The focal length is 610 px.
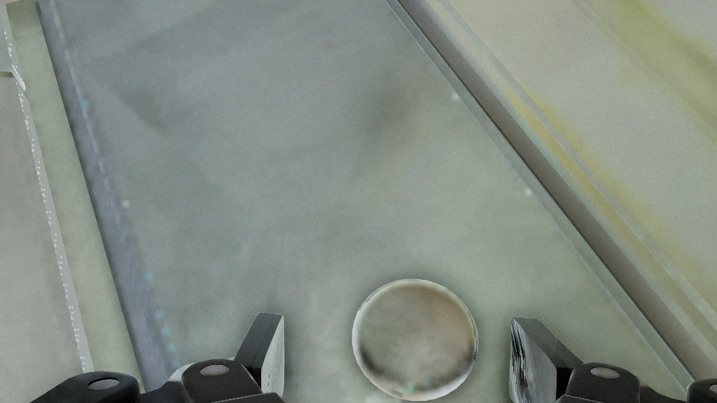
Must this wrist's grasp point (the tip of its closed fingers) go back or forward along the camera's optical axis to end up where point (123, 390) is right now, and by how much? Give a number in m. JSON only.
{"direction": "back", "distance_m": 0.060}

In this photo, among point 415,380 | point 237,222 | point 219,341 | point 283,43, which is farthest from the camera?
point 283,43

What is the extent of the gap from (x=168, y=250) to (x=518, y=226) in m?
0.11

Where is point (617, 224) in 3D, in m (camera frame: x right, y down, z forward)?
(0.084, 0.008, 0.198)

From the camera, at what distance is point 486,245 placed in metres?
0.19

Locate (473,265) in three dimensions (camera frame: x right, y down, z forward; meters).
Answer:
(0.035, 0.019, 0.185)

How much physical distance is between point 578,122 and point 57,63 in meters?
0.20

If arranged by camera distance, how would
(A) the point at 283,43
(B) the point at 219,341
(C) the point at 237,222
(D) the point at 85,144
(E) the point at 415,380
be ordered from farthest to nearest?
(A) the point at 283,43, (D) the point at 85,144, (C) the point at 237,222, (B) the point at 219,341, (E) the point at 415,380

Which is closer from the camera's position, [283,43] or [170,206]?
[170,206]

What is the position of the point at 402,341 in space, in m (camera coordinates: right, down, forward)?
(0.011, 0.034, 0.150)

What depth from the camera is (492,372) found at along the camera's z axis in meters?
0.17

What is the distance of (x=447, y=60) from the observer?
0.843 feet

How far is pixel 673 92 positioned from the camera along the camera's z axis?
23.2 centimetres

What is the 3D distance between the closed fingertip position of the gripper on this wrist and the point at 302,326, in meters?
0.03

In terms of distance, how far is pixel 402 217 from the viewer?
19.4 cm

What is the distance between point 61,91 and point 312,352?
143mm

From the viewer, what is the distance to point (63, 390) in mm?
105

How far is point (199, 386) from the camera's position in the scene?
0.351ft

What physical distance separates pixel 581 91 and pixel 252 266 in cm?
13.5

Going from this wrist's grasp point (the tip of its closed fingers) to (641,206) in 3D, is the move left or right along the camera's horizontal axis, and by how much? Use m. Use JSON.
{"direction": "right", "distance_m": 0.081}

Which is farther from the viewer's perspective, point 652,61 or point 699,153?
point 652,61

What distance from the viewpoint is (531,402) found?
14.0 centimetres

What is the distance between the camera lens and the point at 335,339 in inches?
6.76

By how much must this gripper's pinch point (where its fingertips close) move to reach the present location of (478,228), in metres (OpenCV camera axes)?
(0.028, -0.031, 0.027)

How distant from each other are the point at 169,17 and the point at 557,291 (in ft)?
0.59

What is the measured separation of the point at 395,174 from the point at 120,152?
94 millimetres

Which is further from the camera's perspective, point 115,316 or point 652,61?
point 652,61
